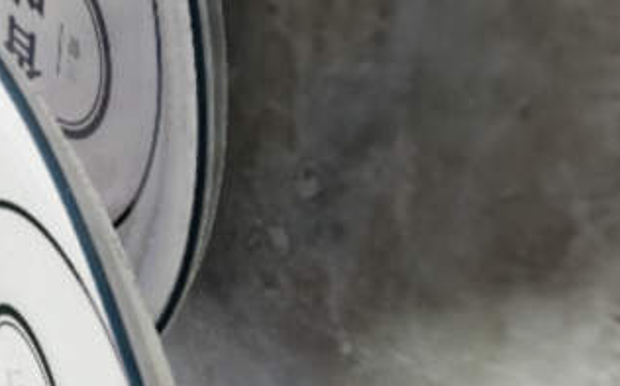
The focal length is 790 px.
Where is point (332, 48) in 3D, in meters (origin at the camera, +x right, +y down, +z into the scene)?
(0.004, -0.027, 0.151)

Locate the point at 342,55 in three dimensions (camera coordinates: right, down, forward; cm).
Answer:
(0.6, -2.5, 15.0)

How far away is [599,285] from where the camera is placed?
127mm

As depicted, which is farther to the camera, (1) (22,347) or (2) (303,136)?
(2) (303,136)

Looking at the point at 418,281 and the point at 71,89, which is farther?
the point at 71,89

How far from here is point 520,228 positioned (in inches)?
5.27

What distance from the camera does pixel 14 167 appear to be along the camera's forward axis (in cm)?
12.6

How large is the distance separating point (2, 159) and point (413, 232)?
0.074 metres

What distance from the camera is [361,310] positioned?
162 millimetres

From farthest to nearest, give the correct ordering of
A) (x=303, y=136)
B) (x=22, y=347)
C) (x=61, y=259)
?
(x=303, y=136) → (x=22, y=347) → (x=61, y=259)

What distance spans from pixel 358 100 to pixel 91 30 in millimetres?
67

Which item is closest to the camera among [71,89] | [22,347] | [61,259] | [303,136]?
[61,259]

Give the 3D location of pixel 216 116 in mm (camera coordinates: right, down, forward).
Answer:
(-17, -14, 146)

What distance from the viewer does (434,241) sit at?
146 mm

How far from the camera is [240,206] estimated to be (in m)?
0.180

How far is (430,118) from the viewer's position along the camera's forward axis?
0.140m

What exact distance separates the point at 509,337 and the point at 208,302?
8.3cm

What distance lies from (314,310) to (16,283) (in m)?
0.065

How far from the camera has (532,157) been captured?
130 mm

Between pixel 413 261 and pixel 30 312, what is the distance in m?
0.071

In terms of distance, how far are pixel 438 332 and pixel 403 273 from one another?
0.042ft

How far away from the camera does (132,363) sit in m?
0.073

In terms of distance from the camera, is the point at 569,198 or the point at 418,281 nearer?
the point at 569,198
